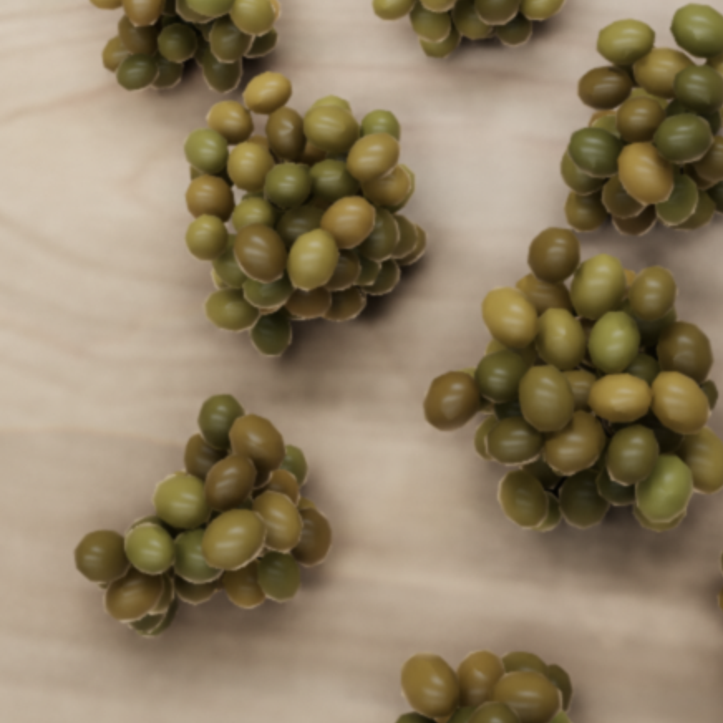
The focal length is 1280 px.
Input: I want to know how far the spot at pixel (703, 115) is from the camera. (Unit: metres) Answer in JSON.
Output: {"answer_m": 0.106}
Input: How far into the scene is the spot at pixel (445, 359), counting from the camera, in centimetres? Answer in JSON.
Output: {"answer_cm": 11.9}
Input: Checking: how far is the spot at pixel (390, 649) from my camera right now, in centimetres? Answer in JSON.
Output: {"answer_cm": 11.3}
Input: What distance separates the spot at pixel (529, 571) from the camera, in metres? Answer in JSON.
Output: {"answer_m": 0.113}
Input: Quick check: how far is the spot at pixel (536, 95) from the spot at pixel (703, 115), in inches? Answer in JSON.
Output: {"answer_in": 0.9}
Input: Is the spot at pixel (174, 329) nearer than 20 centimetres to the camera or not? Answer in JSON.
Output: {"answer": true}
